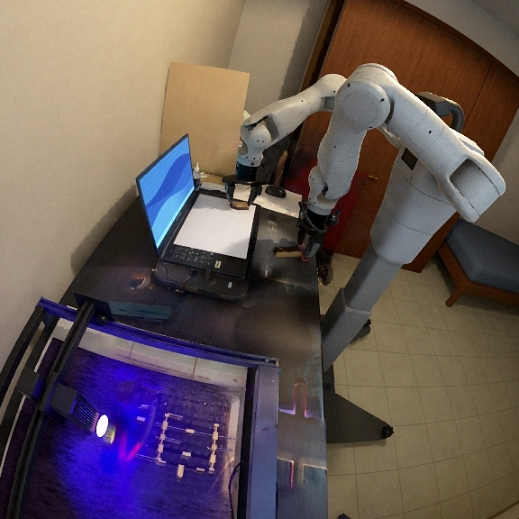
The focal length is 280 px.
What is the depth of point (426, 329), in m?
1.914
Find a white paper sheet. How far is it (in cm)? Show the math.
Position in the image: (205, 225)
Edge pixels: (186, 218), (250, 232)
Apparent span = sqrt((250 - 186)^2 + (232 - 218)^2) = 66 px
True span ≈ 20.8 cm
Distance from the camera = focal length * true span / apparent span = 280 * 20.8 / 66 = 88.2 cm
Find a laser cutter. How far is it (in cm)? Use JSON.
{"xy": [265, 421], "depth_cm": 41.8}
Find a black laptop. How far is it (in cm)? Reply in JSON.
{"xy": [168, 197], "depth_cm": 71.5}
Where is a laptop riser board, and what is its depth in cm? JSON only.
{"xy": [169, 273], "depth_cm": 67.2}
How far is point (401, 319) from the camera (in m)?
1.924
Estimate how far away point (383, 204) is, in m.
0.788
